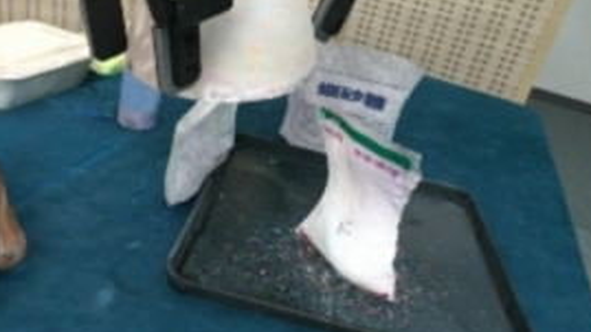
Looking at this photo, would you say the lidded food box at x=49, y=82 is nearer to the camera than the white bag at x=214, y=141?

nope

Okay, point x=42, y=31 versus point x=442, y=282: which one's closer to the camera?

point x=442, y=282

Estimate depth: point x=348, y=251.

17.8 inches

